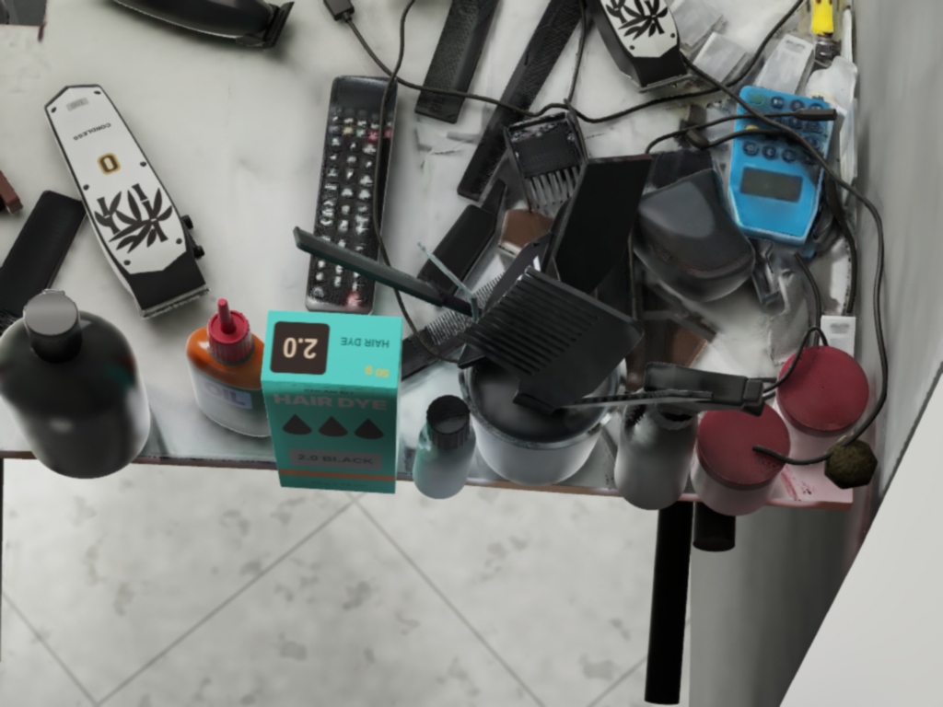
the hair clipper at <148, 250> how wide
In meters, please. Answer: ~0.05 m
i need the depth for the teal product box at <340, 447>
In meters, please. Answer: ~1.43 m
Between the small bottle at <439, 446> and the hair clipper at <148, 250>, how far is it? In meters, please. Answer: ~0.24 m
